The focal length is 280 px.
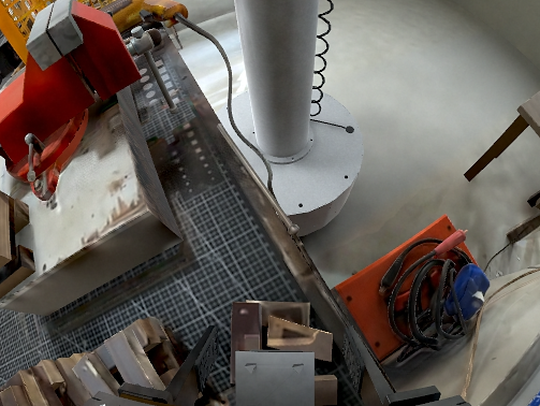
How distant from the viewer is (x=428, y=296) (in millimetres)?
575

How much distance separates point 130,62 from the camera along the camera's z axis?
20.7cm

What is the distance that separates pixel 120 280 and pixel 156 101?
0.229m

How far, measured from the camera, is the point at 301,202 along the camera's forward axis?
76.5cm

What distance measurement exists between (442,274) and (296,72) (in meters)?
0.531

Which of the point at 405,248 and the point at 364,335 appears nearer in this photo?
the point at 364,335

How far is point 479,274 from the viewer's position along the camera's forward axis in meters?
0.510

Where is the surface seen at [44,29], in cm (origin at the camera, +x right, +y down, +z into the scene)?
(-16.2, -12.3, 12.8)

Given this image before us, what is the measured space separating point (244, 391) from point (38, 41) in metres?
0.240

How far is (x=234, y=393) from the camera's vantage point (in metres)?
0.199

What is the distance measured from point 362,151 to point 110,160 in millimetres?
748

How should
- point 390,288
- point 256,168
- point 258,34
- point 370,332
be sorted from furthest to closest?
point 256,168
point 390,288
point 370,332
point 258,34

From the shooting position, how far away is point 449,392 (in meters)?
0.327

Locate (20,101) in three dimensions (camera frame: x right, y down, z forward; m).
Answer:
(-0.208, -0.085, 0.159)

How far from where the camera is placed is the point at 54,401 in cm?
12.0

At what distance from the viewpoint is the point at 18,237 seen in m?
0.187

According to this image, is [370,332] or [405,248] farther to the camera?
[405,248]

